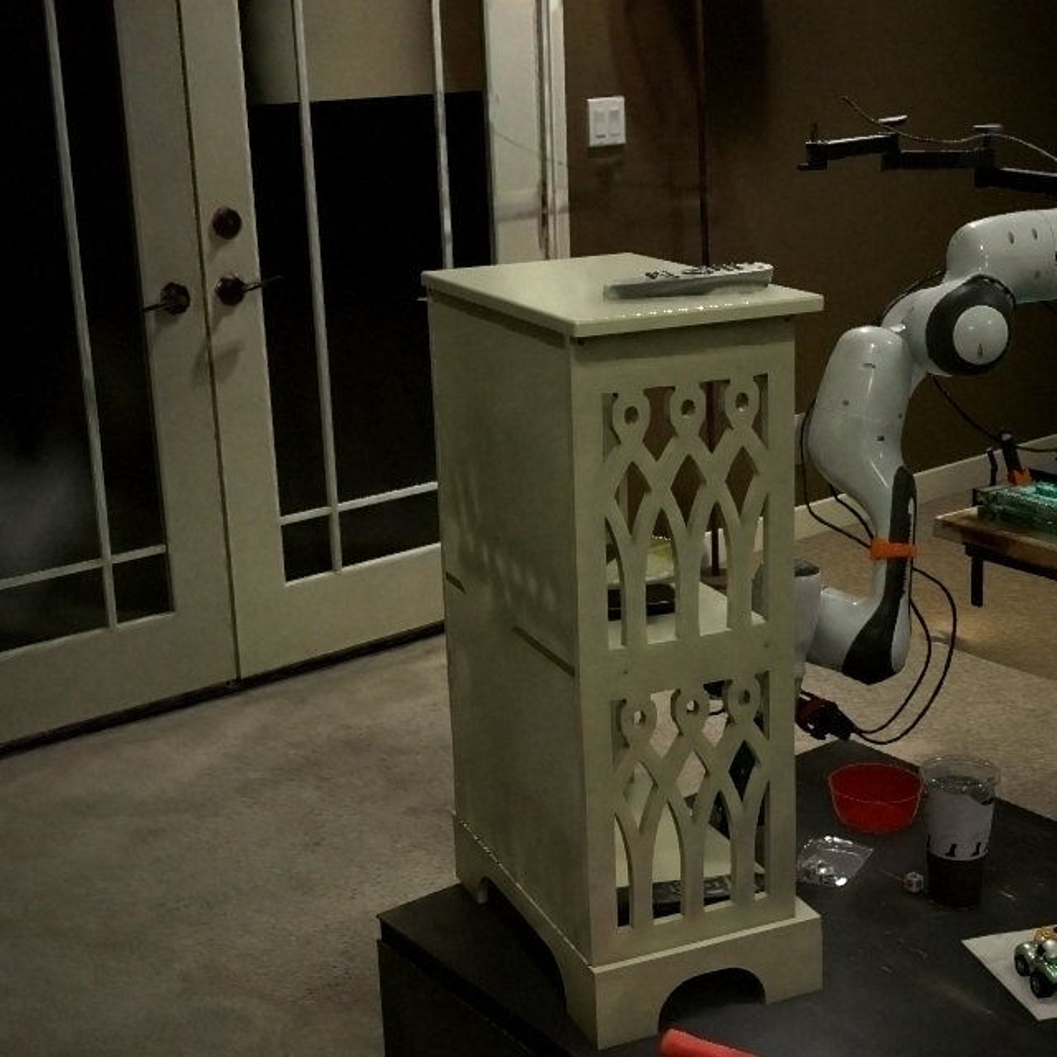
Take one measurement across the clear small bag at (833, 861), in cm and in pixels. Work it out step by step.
True size ≈ 7.5 cm
Edge pixels: (797, 856), (860, 866)
Apparent size = √((860 - 797)² + (866 - 856)²) = 64 px
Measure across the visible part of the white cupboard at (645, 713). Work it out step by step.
True size ≈ 76.9 cm
Edge pixels: (620, 254), (662, 1003)
Apparent size = √((662 - 620)² + (1003 - 254)²) = 750 px
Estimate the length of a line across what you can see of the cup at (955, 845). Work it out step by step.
True size ≈ 6.8 cm
Edge pixels: (926, 844), (987, 848)
Apparent size = √((987 - 926)² + (848 - 844)²) = 61 px
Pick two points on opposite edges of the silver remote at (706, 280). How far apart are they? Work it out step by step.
True size ≈ 16.0 cm
Edge pixels: (603, 287), (771, 276)
Apparent size = √((771 - 603)² + (287 - 276)²) = 168 px
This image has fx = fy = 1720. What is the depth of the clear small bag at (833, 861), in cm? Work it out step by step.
Depth = focal length · true size / apparent size = 1720 · 7.5 / 64 = 201.6 cm
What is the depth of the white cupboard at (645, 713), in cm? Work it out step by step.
Depth = focal length · true size / apparent size = 1720 · 76.9 / 750 = 176.4 cm
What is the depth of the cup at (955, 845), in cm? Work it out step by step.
Depth = focal length · true size / apparent size = 1720 · 6.8 / 61 = 191.7 cm
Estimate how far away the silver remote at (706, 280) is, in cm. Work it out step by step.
Depth = focal length · true size / apparent size = 1720 · 16.0 / 168 = 163.8 cm
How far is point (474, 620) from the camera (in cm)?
190.2
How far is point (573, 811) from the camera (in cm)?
170.7
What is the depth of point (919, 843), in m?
2.141
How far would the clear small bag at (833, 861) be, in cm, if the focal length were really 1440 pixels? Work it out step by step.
Depth = focal length · true size / apparent size = 1440 · 7.5 / 64 = 168.8 cm
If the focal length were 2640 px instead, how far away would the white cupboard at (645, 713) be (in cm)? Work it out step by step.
Depth = focal length · true size / apparent size = 2640 · 76.9 / 750 = 270.7 cm
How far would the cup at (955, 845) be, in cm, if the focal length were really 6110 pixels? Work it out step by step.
Depth = focal length · true size / apparent size = 6110 · 6.8 / 61 = 681.1 cm
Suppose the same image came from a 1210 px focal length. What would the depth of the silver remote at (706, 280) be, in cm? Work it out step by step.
Depth = focal length · true size / apparent size = 1210 · 16.0 / 168 = 115.2 cm
